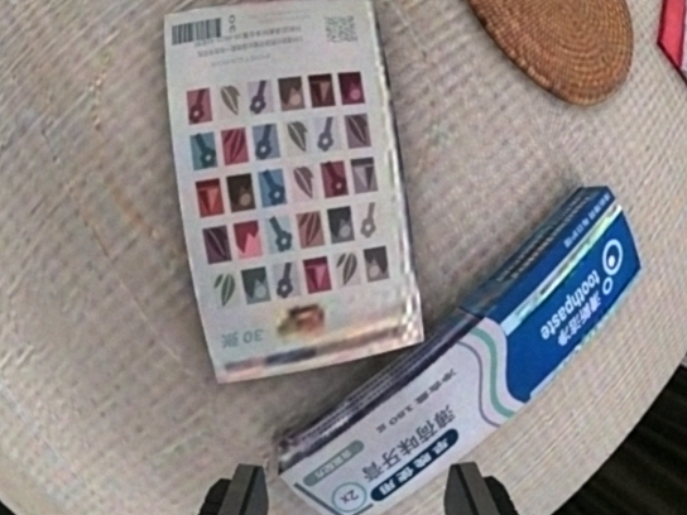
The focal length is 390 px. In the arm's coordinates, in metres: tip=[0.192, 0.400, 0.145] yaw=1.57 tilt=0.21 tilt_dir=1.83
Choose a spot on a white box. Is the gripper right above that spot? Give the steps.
White box: pixel (259, 152)
Spot straight below the gripper: (316, 371)
Error right in the picture ≈ -0.024 m
Error up in the picture ≈ 0.106 m
Picture right, in the arm's axes = (cos(yaw), sin(yaw)) = (cos(1.57), sin(1.57)) = (0.001, 1.000)
Picture up, in the arm's axes = (-sin(yaw), cos(yaw)) = (-1.000, 0.001)
Move = error right × picture right + error up × picture up = -0.024 × (0.001, 1.000) + 0.106 × (-1.000, 0.001) = (-0.106, -0.024) m
Goal = tip + move = (0.192, 0.400) + (-0.106, -0.024) = (0.086, 0.376) m
Distance to move = √((-0.106)² + (-0.024)²) = 0.109 m
Lined up (within 0.02 m)? 0.109 ≥ 0.02, so no
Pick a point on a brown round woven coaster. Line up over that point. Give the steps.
Brown round woven coaster: pixel (566, 10)
Spot straight below the gripper: (316, 371)
Error right in the picture ≈ 0.159 m
Error up in the picture ≈ 0.210 m
Picture right, in the arm's axes = (cos(yaw), sin(yaw)) = (cos(1.57), sin(1.57)) = (0.001, 1.000)
Picture up, in the arm's axes = (-sin(yaw), cos(yaw)) = (-1.000, 0.001)
Move = error right × picture right + error up × picture up = 0.159 × (0.001, 1.000) + 0.210 × (-1.000, 0.001) = (-0.210, 0.159) m
Goal = tip + move = (0.192, 0.400) + (-0.210, 0.159) = (-0.018, 0.559) m
Distance to move = √((-0.210)² + 0.159²) = 0.263 m
Lined up already (within 0.02 m)? 0.263 ≥ 0.02, so no
